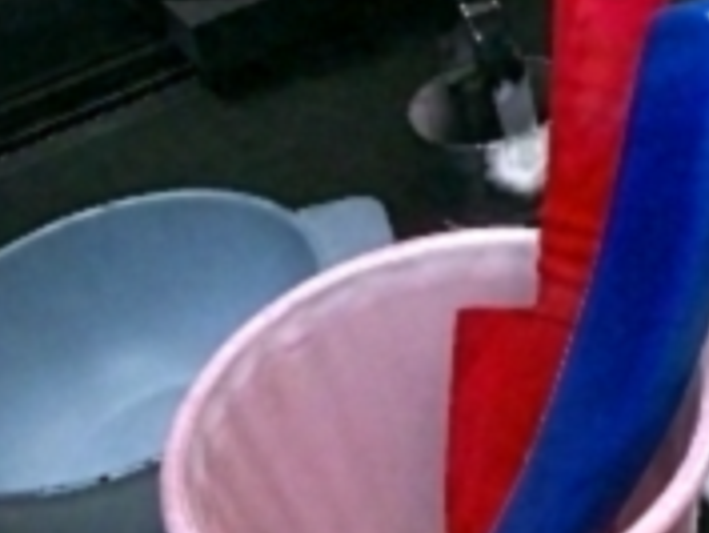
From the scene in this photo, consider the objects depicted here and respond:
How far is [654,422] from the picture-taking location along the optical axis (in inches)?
9.03

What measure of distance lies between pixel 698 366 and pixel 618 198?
3.3 cm

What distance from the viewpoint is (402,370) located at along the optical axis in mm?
284

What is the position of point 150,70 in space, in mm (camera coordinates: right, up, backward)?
(-87, 86, -602)

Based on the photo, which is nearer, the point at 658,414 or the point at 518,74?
the point at 658,414

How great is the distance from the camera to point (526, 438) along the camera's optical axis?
27.2 centimetres

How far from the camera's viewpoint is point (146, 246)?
0.431 m

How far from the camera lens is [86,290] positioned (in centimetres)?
43.4

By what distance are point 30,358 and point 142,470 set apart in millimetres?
112

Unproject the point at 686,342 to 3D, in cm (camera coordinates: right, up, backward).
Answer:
(5.6, -1.3, -22.3)

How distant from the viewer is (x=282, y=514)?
269mm

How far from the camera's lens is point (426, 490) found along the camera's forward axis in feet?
0.973

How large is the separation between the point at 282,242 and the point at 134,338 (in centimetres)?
6.3

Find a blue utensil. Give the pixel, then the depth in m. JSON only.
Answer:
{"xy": [638, 298], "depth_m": 0.226}

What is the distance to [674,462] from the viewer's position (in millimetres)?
255

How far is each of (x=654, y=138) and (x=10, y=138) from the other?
0.409m
